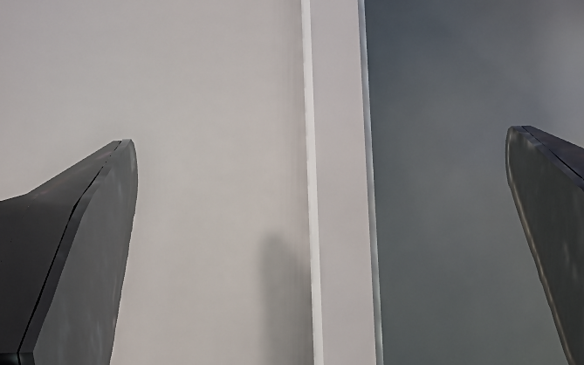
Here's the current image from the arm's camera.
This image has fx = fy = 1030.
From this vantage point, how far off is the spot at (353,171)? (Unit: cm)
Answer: ~12.4 cm
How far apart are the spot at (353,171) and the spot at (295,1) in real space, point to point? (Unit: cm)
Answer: ~7.9 cm
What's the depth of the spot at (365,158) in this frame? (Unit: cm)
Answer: ~12.4 cm
